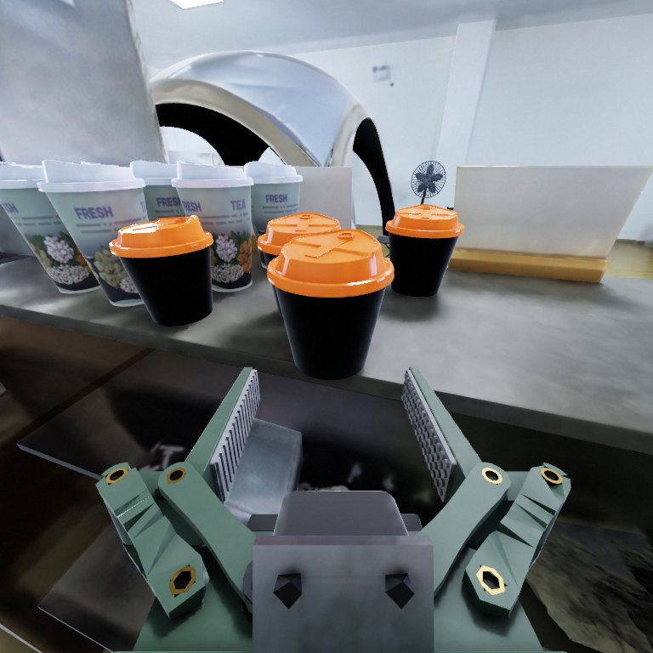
1. the black cup at [167, 280] vs the white sign at [565, 216], which is further away
Format: JSON
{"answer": "white sign"}
2. For pixel [478, 292] and pixel [506, 400], which is farther from the camera? Format: JSON
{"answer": "pixel [478, 292]"}
3. is pixel [243, 380] nearer to camera compared to pixel [491, 309]
Format: JSON
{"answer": true}
4. How far into the scene is pixel [346, 652], counting from the camera in cm? Format: JSON
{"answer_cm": 4.3}
5. Let me know the depth of pixel [364, 317]. Give it in cm. Format: JSON
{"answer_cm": 19.7}
